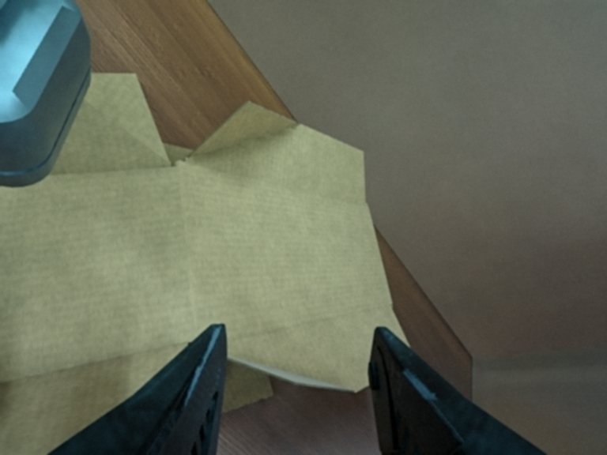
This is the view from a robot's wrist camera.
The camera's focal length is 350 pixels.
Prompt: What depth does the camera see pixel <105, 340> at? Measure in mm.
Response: Looks like 199 mm.

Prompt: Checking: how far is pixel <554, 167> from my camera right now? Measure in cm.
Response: Depth: 42.8 cm.

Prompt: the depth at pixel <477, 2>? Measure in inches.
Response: I'd estimate 14.0 in.

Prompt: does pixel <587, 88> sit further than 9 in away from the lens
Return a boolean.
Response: True

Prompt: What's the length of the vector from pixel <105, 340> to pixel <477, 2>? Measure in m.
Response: Around 0.442 m.

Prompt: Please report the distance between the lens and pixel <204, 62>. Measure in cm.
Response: 41.5 cm, roughly.

